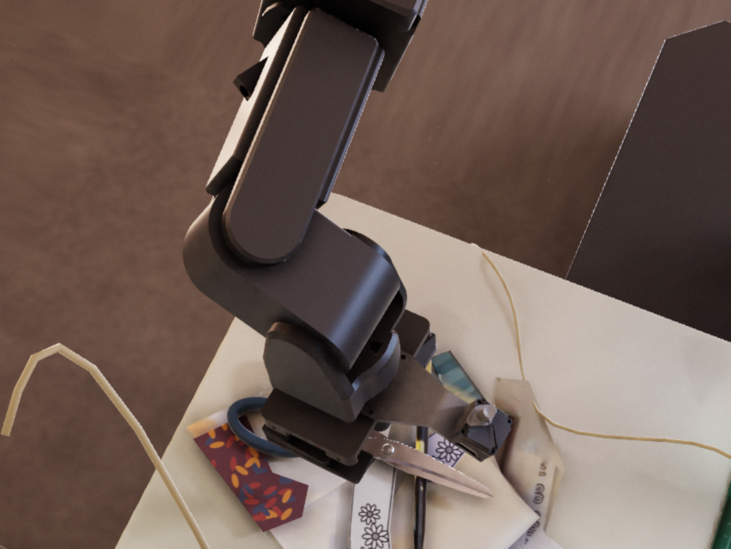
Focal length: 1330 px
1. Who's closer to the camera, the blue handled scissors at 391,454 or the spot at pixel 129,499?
the blue handled scissors at 391,454
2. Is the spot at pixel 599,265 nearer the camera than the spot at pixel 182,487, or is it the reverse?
the spot at pixel 182,487
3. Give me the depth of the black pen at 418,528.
0.88 metres
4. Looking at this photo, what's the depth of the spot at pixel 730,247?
1.60 metres
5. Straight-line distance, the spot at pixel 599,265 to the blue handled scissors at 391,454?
0.74 metres
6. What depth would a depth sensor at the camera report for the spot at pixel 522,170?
1.93 metres
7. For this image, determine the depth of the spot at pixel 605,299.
0.98 metres
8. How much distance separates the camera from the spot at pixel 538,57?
2.02 metres
